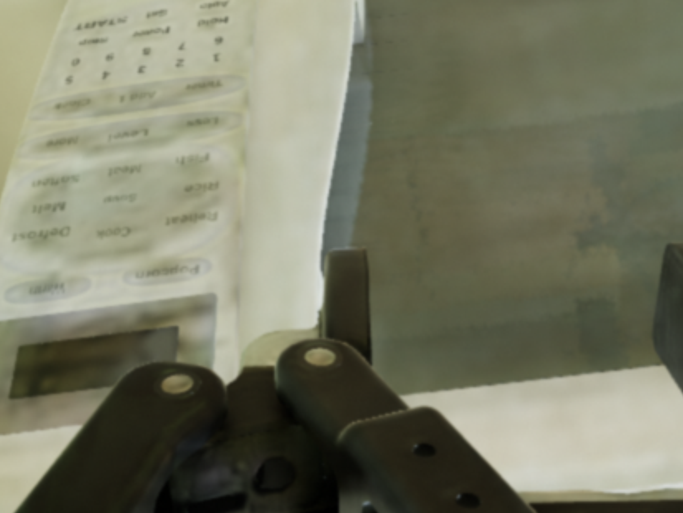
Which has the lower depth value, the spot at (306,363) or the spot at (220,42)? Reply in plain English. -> It's the spot at (306,363).
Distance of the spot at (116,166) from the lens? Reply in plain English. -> Close to 341 mm.
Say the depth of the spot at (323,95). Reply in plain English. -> Around 324 mm.
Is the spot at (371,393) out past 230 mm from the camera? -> No
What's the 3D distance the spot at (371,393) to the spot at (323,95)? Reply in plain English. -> Best guess: 221 mm.
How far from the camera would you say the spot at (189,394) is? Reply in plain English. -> Depth: 116 mm.
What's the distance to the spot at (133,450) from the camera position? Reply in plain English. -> The depth is 105 mm.
